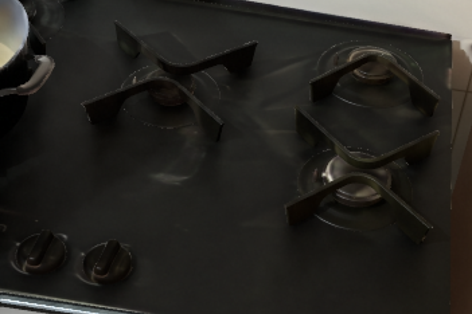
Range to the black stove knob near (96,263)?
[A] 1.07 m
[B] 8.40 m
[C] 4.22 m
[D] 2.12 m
A
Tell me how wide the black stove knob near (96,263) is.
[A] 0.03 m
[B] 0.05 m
B
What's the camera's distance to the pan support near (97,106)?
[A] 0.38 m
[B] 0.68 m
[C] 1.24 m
C
